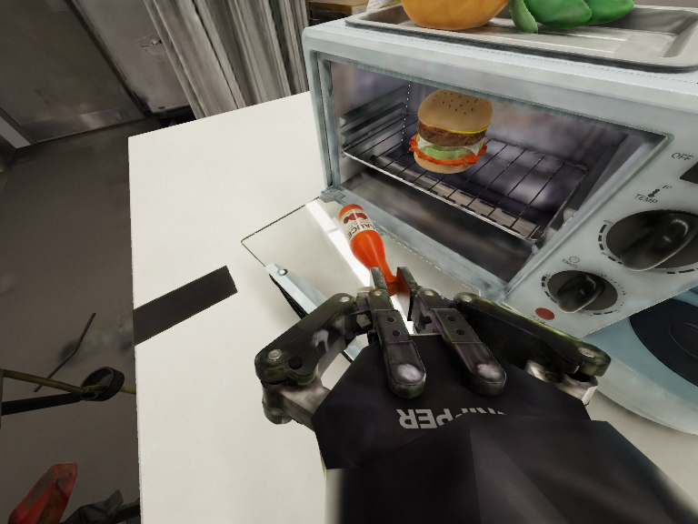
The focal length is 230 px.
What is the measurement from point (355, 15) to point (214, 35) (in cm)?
161.7

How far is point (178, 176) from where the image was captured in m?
0.441

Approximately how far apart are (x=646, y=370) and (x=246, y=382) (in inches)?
12.86

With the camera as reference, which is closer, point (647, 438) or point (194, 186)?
point (647, 438)

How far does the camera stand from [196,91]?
4.609 ft

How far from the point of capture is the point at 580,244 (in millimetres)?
152

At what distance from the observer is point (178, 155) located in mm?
488

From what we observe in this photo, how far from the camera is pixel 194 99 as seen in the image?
4.701 ft

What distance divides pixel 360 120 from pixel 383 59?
0.428ft

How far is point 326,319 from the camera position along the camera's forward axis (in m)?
0.105

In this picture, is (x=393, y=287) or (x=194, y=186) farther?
(x=194, y=186)

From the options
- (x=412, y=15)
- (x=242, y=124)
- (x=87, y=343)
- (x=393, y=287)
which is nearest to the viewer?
(x=393, y=287)

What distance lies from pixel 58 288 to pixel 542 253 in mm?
1984

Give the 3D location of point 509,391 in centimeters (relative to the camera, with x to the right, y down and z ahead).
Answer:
(5.1, 4.1, 7.4)

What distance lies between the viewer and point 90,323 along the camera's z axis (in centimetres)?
110.2

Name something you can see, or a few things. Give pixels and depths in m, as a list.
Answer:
- toy hamburger [463, 141]: 0.218 m
- red bottle [364, 246]: 0.191 m

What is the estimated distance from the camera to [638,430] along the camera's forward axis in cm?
19.0

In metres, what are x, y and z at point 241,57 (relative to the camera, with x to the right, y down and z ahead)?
(-0.655, -1.241, 1.429)
